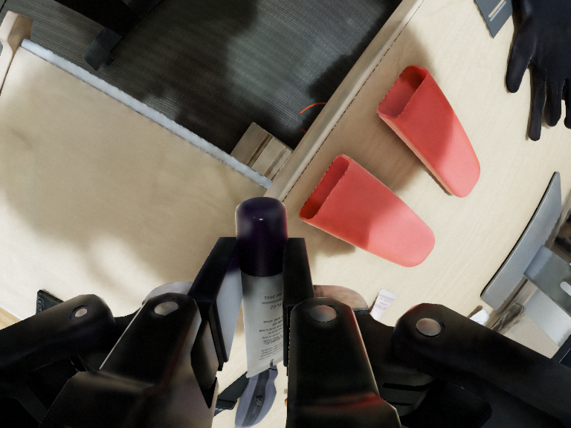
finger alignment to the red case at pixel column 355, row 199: 4.7 centimeters to the right / 1.0 centimeters up
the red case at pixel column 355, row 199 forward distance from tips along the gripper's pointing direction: 5.6 centimeters
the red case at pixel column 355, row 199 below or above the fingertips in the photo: above
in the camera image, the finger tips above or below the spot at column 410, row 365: above
